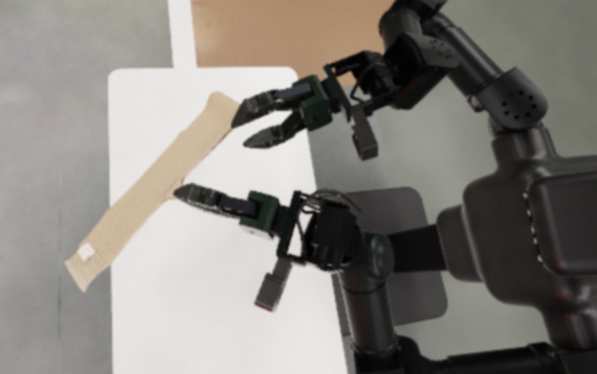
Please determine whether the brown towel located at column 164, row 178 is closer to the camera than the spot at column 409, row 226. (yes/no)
yes
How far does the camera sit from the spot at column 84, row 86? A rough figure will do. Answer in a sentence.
The spot at column 84, row 86 appears at a camera distance of 1.8 metres.
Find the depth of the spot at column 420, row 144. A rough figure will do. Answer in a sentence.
From the viewpoint of this photo, the spot at column 420, row 144 is 2.3 metres away.
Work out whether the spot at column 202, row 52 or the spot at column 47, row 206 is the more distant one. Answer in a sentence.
Checking the spot at column 202, row 52 against the spot at column 47, row 206, the farther from the camera turns out to be the spot at column 202, row 52.
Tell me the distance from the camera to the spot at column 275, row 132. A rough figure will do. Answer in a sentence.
The spot at column 275, row 132 is at a depth of 0.7 metres.
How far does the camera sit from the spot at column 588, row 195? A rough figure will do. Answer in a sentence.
The distance between the lens and the spot at column 588, row 195 is 0.6 metres.
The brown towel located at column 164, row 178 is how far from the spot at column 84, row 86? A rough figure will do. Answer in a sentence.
Measured in 3D, the distance from the spot at column 84, row 86 to the brown towel located at column 164, row 178 is 1.5 metres.
